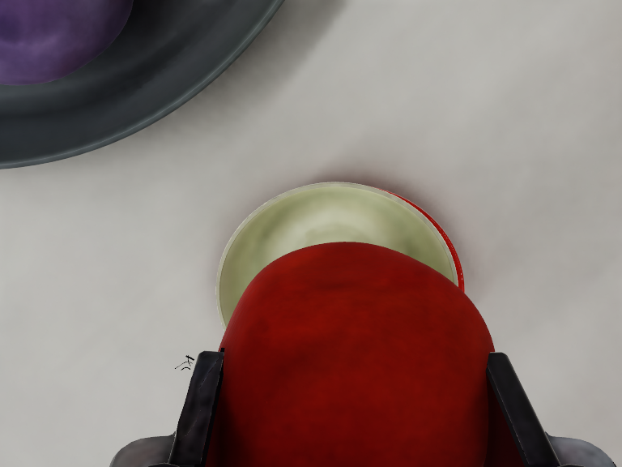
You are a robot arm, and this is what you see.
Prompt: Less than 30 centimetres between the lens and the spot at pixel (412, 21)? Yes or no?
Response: yes

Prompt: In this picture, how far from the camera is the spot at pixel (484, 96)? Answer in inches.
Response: 8.7

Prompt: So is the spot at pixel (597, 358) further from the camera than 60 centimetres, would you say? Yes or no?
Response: no

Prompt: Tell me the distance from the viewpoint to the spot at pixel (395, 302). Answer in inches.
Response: 5.2

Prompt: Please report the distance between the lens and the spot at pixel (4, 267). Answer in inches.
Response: 9.7

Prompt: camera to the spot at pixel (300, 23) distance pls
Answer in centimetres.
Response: 21.0

